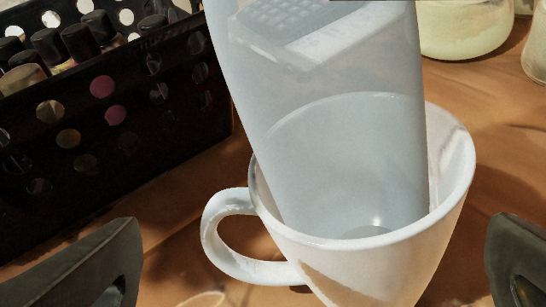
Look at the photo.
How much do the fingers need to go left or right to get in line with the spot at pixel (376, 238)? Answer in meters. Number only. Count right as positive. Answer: +0.02
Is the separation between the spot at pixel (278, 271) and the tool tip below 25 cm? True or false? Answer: true
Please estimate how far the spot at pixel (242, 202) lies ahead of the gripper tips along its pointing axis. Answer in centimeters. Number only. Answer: 5
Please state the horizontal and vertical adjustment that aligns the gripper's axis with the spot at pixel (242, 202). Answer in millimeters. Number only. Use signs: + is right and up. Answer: -22, -29
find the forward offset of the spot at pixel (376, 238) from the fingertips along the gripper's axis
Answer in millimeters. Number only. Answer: 15
